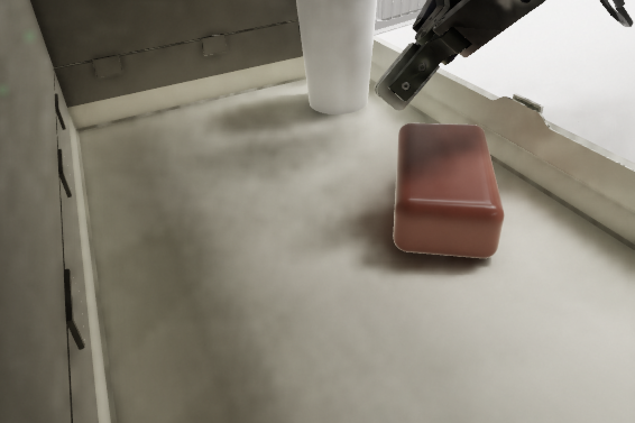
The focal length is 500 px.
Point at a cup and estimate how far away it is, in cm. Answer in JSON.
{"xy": [341, 56], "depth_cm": 40.0}
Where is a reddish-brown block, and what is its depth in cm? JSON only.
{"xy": [443, 201], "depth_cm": 26.1}
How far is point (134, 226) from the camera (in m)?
0.324
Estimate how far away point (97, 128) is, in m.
0.449
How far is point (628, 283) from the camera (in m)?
0.251
